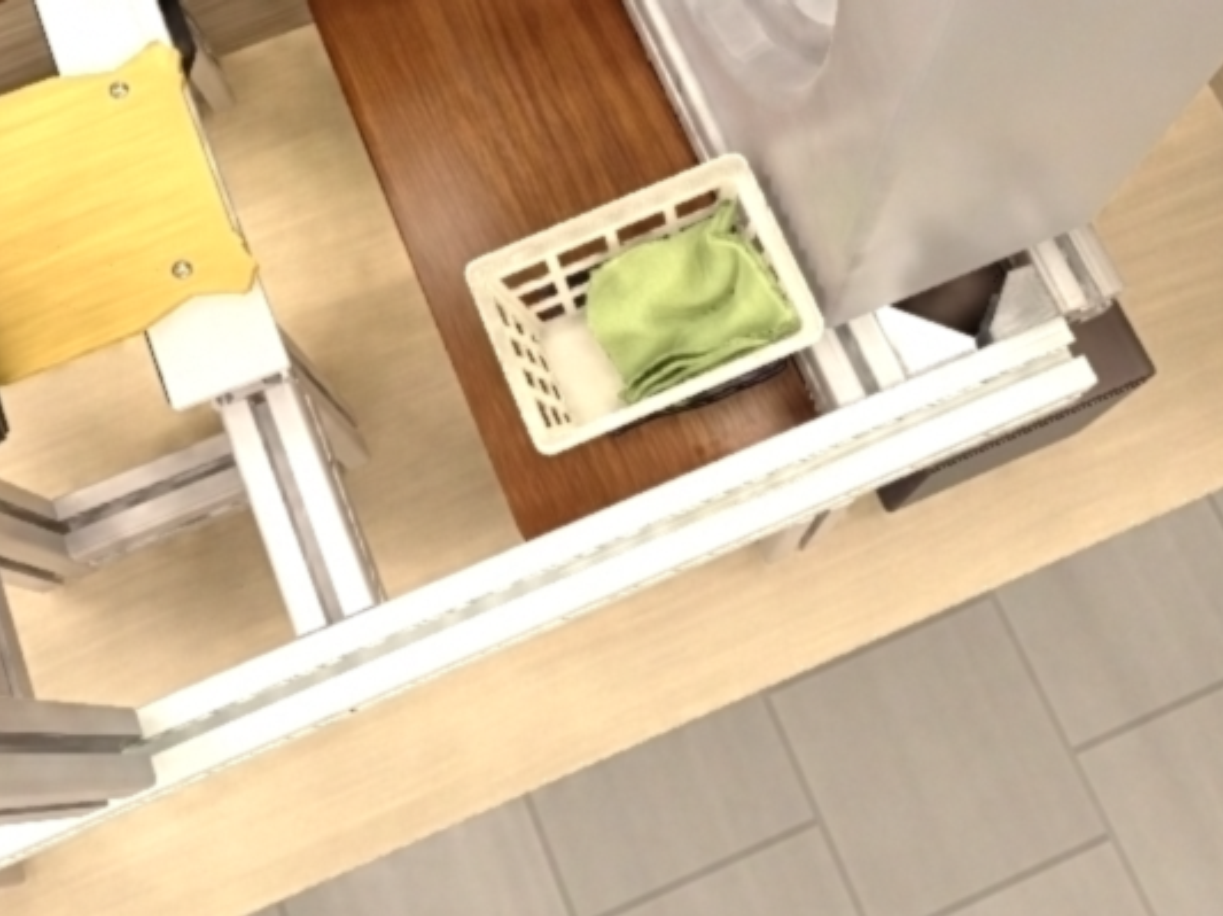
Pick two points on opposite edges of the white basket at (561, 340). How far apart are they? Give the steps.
True span ≈ 14.6 cm
Edge pixels: (500, 362), (786, 241)
Apparent span = √((786 - 500)² + (362 - 241)²) = 311 px
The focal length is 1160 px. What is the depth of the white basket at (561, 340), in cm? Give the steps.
Depth = focal length · true span / apparent span = 1160 · 14.6 / 311 = 54.5 cm
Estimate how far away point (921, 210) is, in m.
0.46
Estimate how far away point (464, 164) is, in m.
0.63
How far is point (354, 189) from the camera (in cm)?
77.2
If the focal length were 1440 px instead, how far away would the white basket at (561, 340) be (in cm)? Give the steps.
Depth = focal length · true span / apparent span = 1440 · 14.6 / 311 = 67.6 cm
